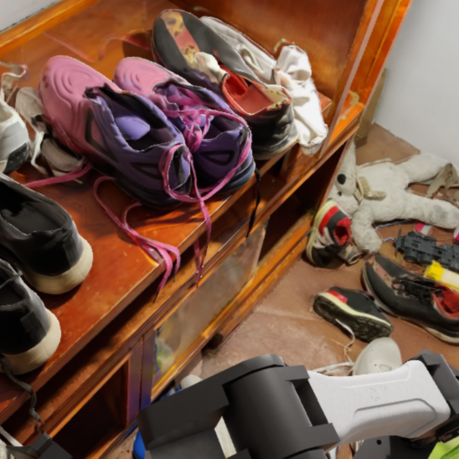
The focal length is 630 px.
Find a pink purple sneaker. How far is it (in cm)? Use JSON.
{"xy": [148, 177], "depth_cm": 87.1}
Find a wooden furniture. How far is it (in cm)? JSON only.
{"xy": [192, 312], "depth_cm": 117.4}
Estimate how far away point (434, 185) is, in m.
1.89
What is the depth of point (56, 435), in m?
1.25
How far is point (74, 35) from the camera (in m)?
1.11
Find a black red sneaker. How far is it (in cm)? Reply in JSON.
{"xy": [381, 278], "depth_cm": 164.4}
